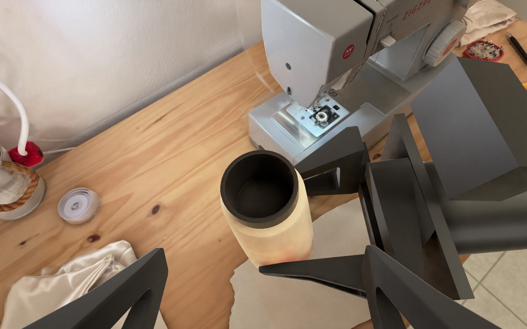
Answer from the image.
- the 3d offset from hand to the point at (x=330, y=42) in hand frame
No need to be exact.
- right: 0.06 m / up: 0.07 m / forward: 0.22 m
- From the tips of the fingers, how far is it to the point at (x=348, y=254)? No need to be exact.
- 0.37 m
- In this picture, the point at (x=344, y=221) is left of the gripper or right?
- right
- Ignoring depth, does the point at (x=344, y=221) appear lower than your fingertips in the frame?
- no
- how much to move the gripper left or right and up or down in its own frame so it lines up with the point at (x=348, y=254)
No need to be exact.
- right: 0.13 m / down: 0.24 m
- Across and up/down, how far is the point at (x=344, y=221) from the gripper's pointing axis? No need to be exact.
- right: 0.13 m / down: 0.21 m
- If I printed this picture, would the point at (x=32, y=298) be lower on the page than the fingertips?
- yes
